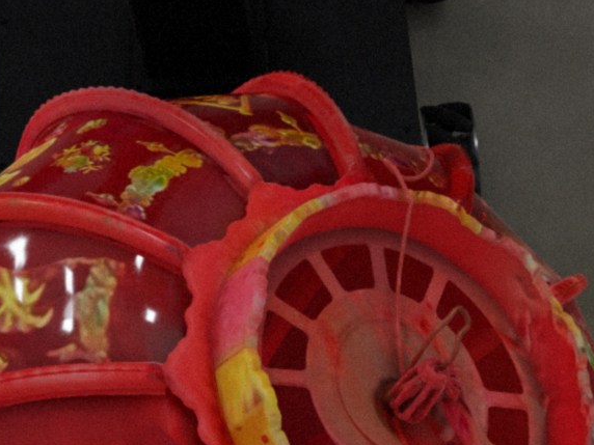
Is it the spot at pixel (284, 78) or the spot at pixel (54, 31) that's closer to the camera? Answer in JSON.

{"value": "spot at pixel (284, 78)"}

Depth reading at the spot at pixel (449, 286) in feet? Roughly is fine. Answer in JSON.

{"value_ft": 4}

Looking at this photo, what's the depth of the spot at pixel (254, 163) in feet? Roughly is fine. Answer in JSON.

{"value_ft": 4}

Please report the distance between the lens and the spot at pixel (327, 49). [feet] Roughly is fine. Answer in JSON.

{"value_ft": 7}

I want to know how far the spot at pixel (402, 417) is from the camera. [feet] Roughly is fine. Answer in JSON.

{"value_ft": 3}

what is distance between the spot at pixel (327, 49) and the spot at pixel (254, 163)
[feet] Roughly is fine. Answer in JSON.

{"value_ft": 3}

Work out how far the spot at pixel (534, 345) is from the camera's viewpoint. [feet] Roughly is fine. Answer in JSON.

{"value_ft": 4}

